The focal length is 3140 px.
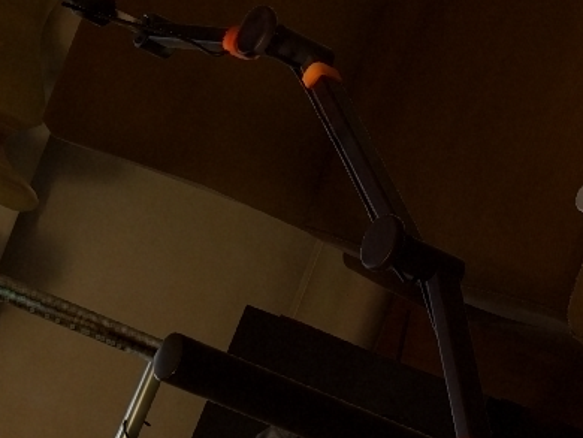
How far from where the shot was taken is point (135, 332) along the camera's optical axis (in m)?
3.131

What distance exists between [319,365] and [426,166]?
26.6 cm

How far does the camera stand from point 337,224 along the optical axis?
380.4 cm

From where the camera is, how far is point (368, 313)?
4.412 meters

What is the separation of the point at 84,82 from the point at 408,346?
2.564ft

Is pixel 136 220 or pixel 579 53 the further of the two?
pixel 136 220

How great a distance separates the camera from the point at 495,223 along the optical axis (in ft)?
11.398

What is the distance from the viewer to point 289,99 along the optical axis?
382.9 centimetres

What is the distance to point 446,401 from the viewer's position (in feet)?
11.308

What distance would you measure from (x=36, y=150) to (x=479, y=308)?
2.267 ft

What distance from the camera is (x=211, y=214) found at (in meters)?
4.287

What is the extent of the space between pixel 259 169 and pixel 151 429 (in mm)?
595

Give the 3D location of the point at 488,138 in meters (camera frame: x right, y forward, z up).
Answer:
(0.223, 3.551, 0.092)

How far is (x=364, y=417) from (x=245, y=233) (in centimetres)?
226.1

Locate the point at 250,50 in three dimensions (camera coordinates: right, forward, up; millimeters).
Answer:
(-32, 2465, 132)

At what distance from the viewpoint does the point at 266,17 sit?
8.081ft

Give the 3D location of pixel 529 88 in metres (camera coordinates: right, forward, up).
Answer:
(0.268, 3.516, 0.146)

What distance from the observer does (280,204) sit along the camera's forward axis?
151.37 inches

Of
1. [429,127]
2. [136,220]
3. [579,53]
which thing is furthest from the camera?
[136,220]

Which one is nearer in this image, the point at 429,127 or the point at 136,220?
the point at 429,127

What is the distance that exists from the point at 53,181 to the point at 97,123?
415mm

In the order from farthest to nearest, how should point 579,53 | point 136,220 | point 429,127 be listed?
point 136,220 → point 429,127 → point 579,53
